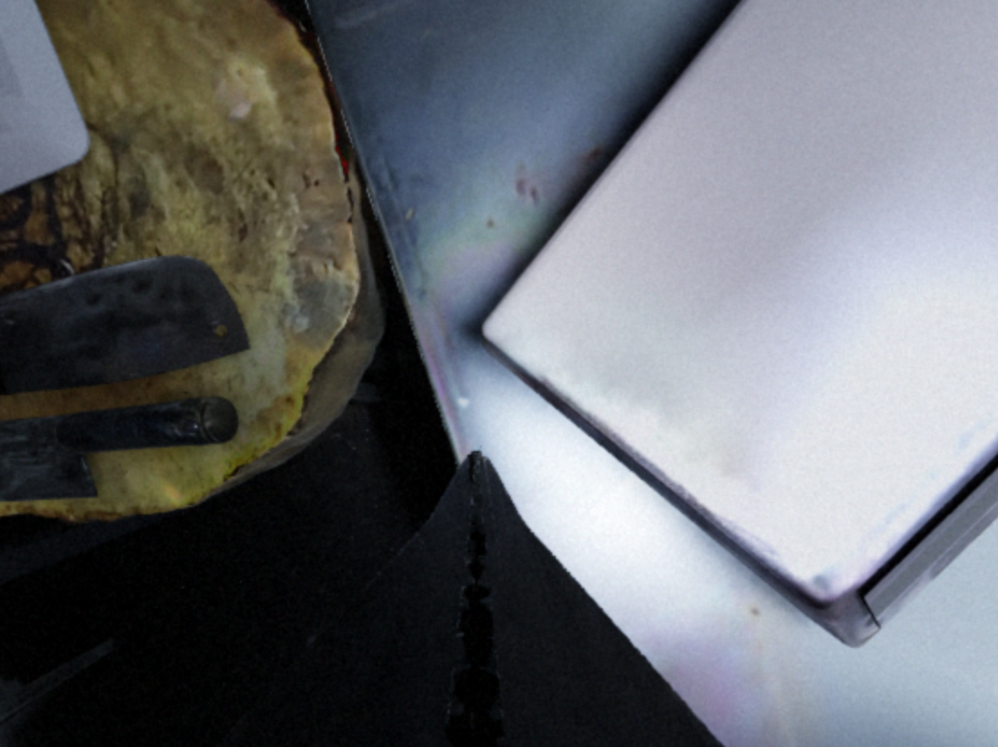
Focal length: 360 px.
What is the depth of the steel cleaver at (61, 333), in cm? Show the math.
Real size ≈ 9.5 cm
Edge pixels: (51, 281), (72, 387)
Size in pixels = √((72 - 51)² + (387 - 281)²) = 108 px
Depth = focal length · real size / size in pixels = 360 · 9.5 / 108 = 31.7 cm
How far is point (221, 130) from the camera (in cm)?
31.1
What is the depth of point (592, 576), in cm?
32.4
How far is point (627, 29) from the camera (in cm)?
28.7
